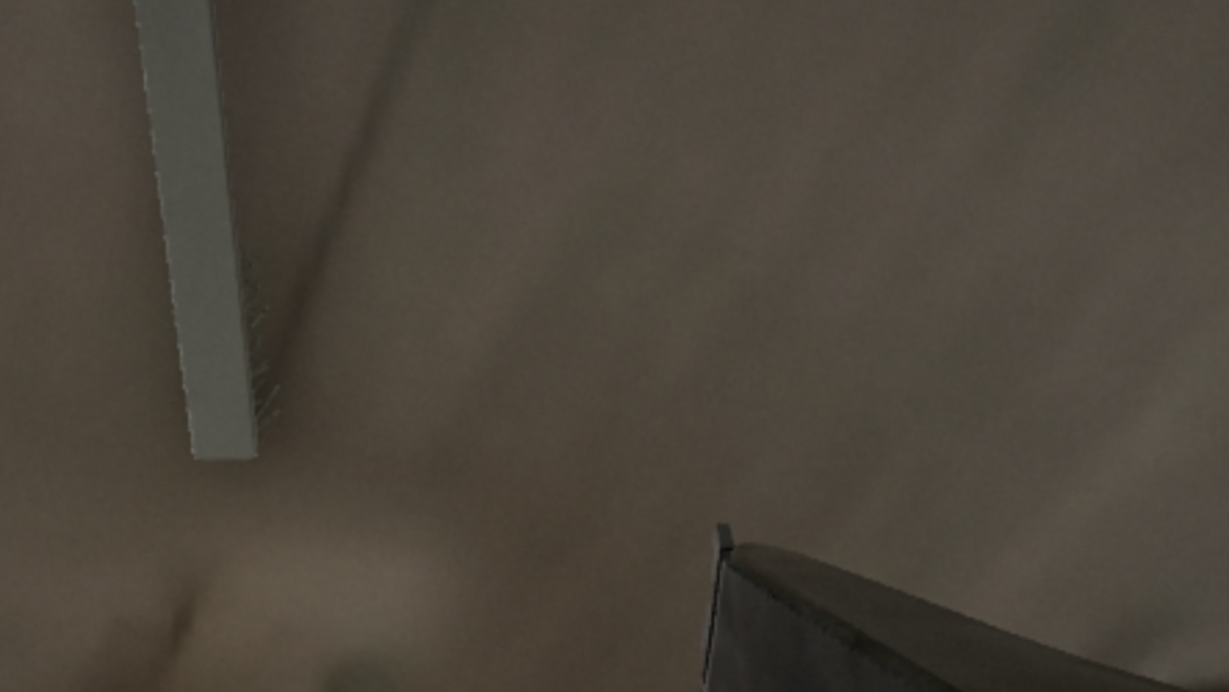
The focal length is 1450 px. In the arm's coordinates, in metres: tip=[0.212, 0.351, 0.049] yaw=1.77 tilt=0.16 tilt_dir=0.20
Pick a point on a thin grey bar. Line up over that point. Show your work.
Thin grey bar: at (200, 239)
Going straight down, the gripper lands at: (363, 4)
Offset right in the image ≈ -0.026 m
Offset up in the image ≈ -0.033 m
Image right, in the arm's axes = (cos(yaw), sin(yaw)) = (cos(1.77), sin(1.77)) = (-0.198, 0.980)
Image up, in the arm's axes = (-sin(yaw), cos(yaw)) = (-0.980, -0.198)
Move = offset right × image right + offset up × image up = -0.026 × (-0.198, 0.980) + (-0.033) × (-0.980, -0.198) = (0.037, -0.019) m
Goal = tip + move = (0.212, 0.351) + (0.037, -0.019) = (0.249, 0.332) m
Distance to move = √(0.037² + (-0.019)²) = 0.042 m
Lined up before moving (within 0.02 m)? 0.042 ≥ 0.02, so no
